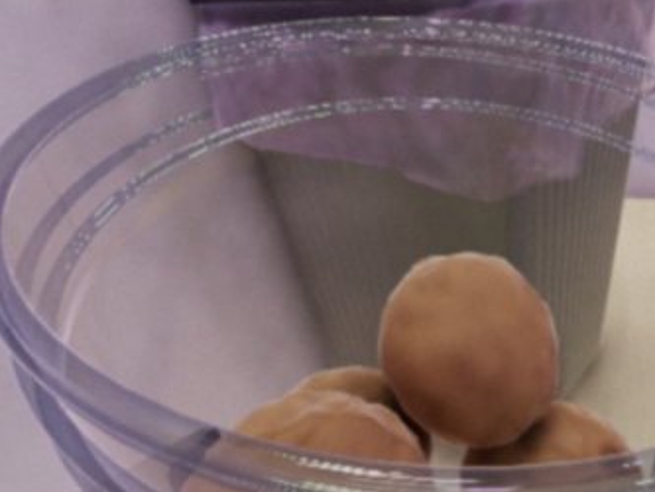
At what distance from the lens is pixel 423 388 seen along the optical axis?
3.40 inches

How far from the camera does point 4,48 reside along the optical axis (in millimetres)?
215

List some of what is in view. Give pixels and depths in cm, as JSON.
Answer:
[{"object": "brown ball", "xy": [459, 351], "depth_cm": 8.3}]

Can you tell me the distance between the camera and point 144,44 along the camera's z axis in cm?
26.2

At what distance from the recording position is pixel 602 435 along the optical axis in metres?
0.086
